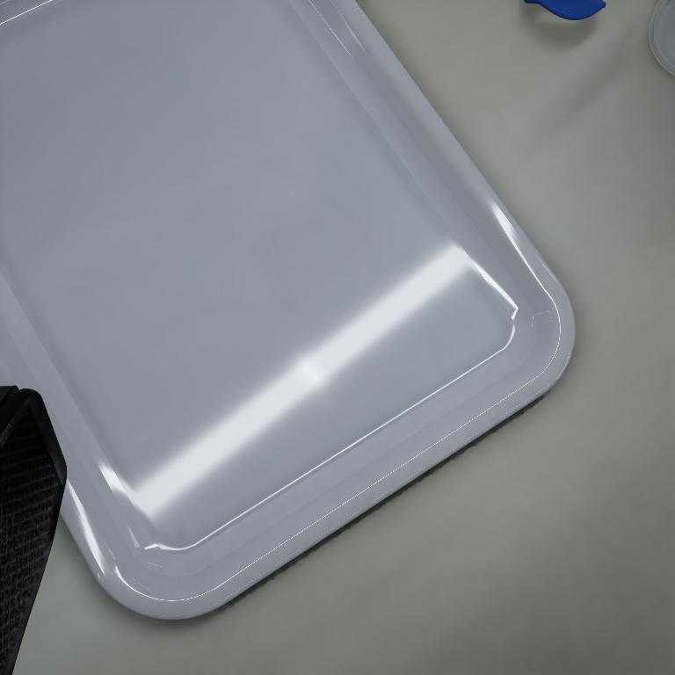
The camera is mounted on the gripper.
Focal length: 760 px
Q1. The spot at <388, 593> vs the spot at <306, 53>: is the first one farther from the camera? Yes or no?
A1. no

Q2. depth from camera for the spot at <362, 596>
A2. 26.3 cm

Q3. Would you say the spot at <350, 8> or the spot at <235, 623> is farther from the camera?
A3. the spot at <350, 8>

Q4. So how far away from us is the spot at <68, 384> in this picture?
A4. 27.3 cm

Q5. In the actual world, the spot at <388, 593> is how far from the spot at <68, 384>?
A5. 13.5 cm

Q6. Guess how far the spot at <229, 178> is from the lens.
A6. 29.6 cm

